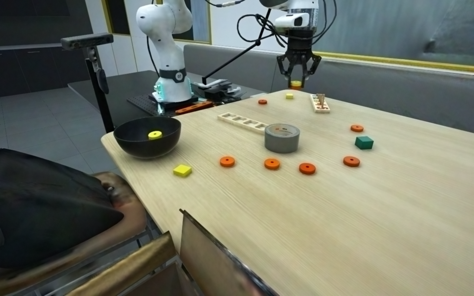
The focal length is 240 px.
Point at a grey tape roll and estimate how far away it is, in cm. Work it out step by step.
Position in the image: (286, 136)
Opposite edges: (264, 138), (299, 138)
Size in the image = 299 - 264 = 35 px
Real size ≈ 9.2 cm
Depth = focal length * real size / size in the image = 240 * 9.2 / 35 = 63.1 cm
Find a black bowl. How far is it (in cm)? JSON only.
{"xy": [136, 147], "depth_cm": 58.4}
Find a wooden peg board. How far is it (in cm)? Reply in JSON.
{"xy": [321, 106], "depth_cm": 96.4}
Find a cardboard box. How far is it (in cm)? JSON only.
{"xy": [201, 262], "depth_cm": 32.8}
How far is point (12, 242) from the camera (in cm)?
60.0
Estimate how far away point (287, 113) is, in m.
0.93
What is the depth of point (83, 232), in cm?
70.2
